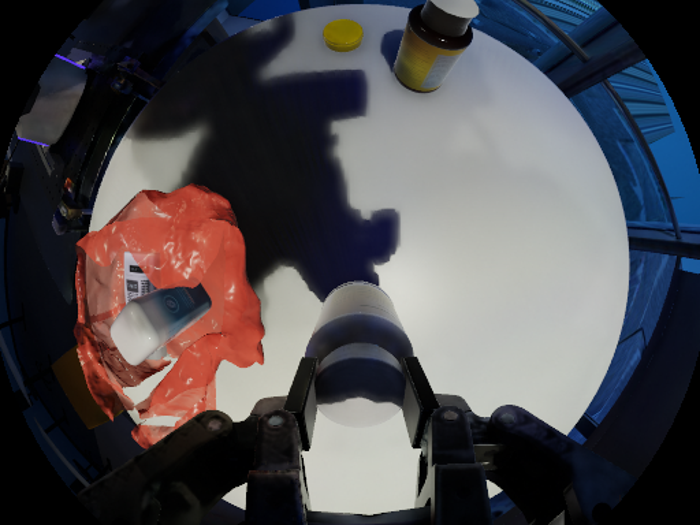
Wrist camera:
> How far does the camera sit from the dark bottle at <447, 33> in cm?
10.7
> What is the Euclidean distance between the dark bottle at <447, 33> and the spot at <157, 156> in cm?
29.5
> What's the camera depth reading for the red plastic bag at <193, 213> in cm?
18.0
